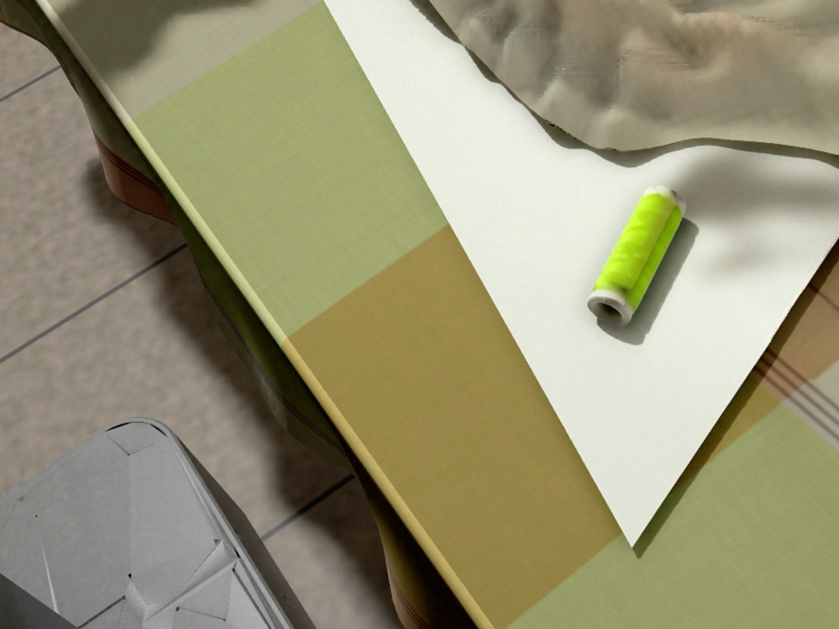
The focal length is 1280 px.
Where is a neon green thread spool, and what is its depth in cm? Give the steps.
Pixel: (608, 290)
Endpoints: (603, 321), (670, 189)
Apparent size = √((670 - 603)² + (321 - 189)²) = 148 px
Actual size ≈ 6.7 cm
Depth = focal length × actual size / apparent size = 1280 × 6.7 / 148 = 57.9 cm
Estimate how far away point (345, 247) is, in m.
0.610
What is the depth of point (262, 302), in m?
0.598
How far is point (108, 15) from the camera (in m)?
0.723
